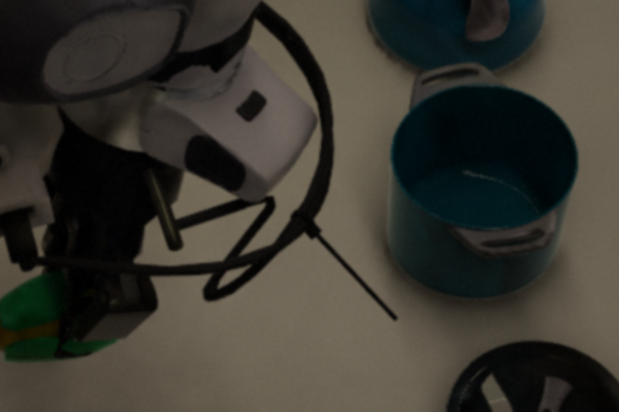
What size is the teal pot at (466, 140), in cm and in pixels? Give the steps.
Physical span ≈ 13.7 cm
Opposite edges: (448, 296), (504, 83)
Span in pixels = √((504 − 448)² + (296 − 83)²) = 220 px
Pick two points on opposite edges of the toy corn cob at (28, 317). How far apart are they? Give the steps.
Physical span ≈ 4.6 cm
Opposite edges: (22, 282), (36, 363)
Span in pixels = √((36 − 22)² + (363 − 282)²) = 82 px
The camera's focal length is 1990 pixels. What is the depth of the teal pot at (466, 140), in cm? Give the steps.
Depth = focal length × physical span ÷ span in pixels = 1990 × 13.7 ÷ 220 = 123.9 cm
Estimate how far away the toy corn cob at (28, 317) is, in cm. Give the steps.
Depth = focal length × physical span ÷ span in pixels = 1990 × 4.6 ÷ 82 = 111.6 cm
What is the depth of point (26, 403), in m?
1.20
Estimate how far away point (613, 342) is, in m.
1.23
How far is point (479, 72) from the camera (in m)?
1.25
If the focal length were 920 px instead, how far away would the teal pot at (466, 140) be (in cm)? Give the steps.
Depth = focal length × physical span ÷ span in pixels = 920 × 13.7 ÷ 220 = 57.3 cm
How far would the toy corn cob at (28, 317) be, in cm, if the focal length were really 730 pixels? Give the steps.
Depth = focal length × physical span ÷ span in pixels = 730 × 4.6 ÷ 82 = 41.0 cm
